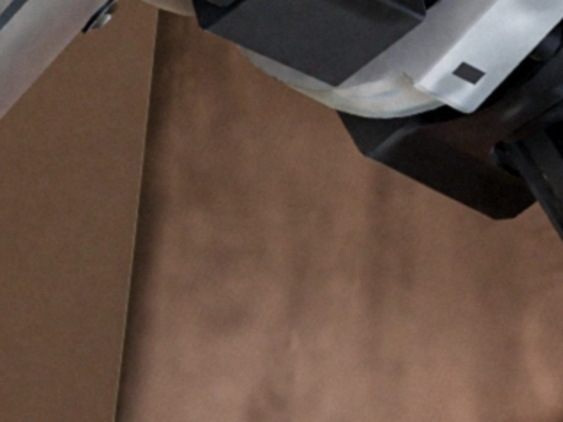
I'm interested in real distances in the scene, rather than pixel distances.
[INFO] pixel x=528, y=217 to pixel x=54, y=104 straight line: 13.4 in
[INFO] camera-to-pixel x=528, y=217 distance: 31.9 in
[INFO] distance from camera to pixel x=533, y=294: 31.5 in
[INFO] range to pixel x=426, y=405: 31.1 in
